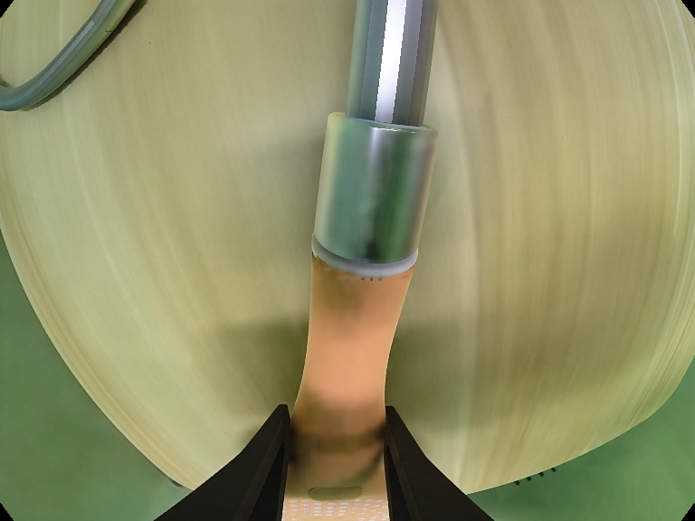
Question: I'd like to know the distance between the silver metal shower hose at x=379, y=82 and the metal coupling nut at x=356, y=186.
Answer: 1.8 cm

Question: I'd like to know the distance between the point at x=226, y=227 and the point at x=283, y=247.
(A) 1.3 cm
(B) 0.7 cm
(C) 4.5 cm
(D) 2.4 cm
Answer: (D)

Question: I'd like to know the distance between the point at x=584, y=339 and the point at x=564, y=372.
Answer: 2.5 cm

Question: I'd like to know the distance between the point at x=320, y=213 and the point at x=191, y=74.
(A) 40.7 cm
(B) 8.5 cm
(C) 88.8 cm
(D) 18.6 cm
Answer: (B)

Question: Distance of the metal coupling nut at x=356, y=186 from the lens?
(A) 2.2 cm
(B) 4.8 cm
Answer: (B)

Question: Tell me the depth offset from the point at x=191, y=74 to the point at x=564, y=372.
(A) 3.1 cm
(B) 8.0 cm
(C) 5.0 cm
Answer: (C)

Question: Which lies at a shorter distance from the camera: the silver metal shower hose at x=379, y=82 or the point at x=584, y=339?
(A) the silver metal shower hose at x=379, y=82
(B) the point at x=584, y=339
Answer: (A)

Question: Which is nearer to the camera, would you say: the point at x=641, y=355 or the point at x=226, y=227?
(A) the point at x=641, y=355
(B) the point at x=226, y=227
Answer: (B)

